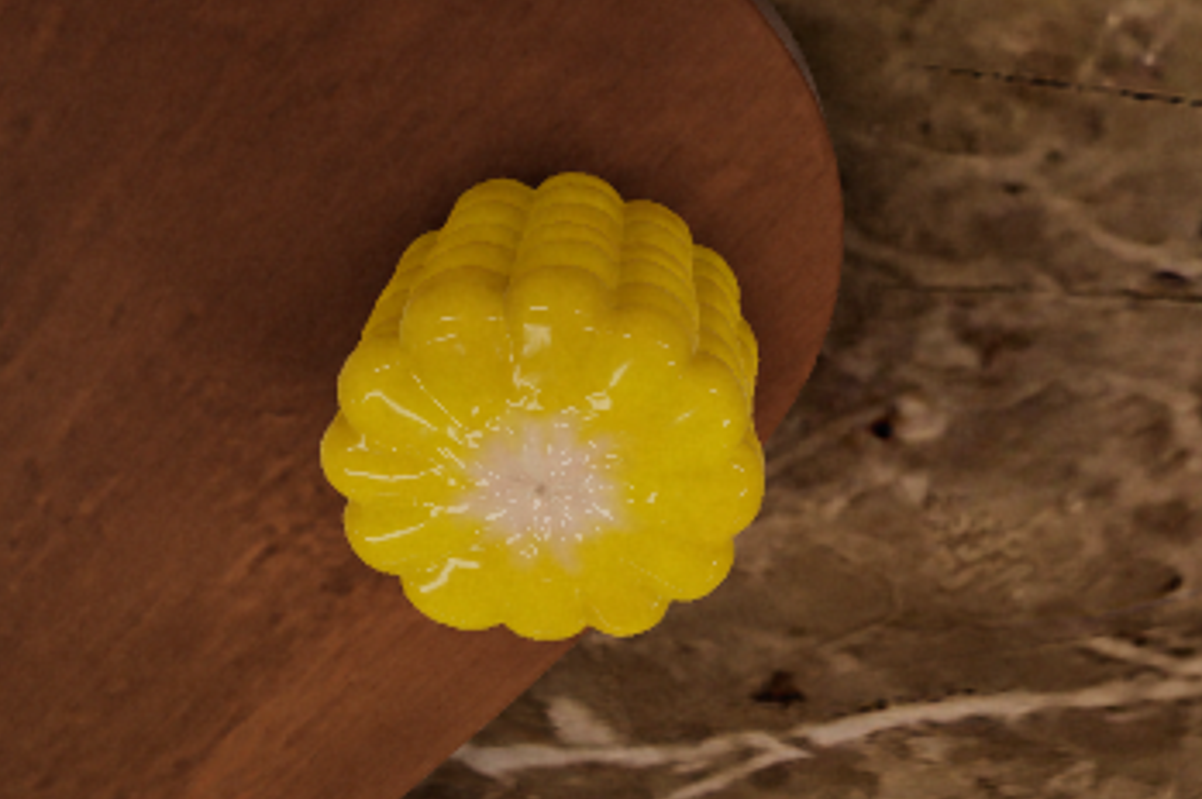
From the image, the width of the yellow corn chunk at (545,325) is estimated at 4.2 centimeters.
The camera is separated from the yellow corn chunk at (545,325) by 11.8 centimeters.
